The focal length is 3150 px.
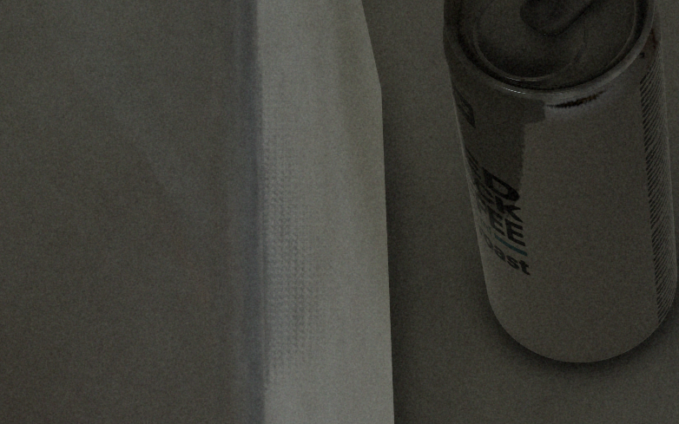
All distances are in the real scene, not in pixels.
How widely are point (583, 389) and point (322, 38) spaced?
18.4 cm

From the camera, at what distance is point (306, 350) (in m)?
0.682

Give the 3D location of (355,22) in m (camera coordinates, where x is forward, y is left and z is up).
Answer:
(0.894, -0.005, 0.054)

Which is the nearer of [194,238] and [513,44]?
[194,238]

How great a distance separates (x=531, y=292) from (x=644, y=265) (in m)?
0.033

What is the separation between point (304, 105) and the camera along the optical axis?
726mm

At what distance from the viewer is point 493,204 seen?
0.859 metres

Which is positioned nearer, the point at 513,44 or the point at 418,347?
the point at 513,44

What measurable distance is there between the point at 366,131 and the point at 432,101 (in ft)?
0.277

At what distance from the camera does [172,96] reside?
2.052 feet

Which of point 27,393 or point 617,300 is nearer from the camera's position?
point 27,393

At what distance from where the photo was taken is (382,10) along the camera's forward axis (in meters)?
0.999

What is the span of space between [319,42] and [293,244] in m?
0.115

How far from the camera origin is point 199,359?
1.959 feet

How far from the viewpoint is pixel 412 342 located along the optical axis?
3.088 ft

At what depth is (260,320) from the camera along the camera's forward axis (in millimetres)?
607

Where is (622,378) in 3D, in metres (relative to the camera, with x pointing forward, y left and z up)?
(0.927, -0.083, -0.049)

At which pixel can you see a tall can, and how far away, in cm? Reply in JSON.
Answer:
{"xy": [531, 17], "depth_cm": 81.1}
